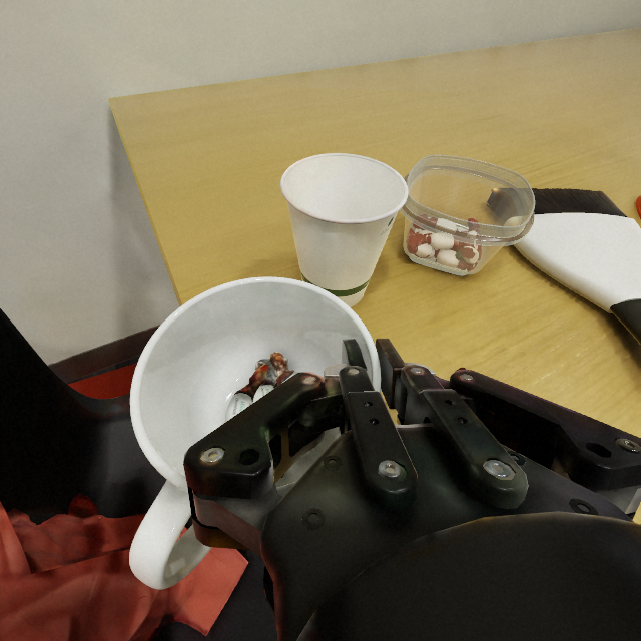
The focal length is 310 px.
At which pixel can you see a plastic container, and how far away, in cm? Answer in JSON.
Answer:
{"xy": [485, 195], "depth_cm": 32.5}

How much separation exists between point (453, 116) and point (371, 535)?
0.698m

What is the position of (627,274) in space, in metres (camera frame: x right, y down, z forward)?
(0.287, -0.043, 0.289)

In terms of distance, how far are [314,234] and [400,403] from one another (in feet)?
0.426

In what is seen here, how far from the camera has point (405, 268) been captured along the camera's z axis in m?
0.324

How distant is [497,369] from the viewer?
0.842 ft

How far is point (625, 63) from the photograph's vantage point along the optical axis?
0.818 meters

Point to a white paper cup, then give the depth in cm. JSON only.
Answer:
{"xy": [352, 235], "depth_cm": 20.6}

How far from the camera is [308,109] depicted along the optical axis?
566 millimetres

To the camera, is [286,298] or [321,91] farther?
[321,91]

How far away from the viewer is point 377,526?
0.213 ft

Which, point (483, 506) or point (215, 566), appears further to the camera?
point (215, 566)

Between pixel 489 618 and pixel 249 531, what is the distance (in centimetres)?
5.8

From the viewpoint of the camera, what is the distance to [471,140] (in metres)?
0.512

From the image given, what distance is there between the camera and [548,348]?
10.67 inches

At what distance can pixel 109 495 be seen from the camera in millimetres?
426

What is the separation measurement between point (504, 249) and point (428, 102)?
1.422ft

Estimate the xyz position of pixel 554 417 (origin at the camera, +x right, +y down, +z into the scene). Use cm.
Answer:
(7.4, 3.1, 9.8)
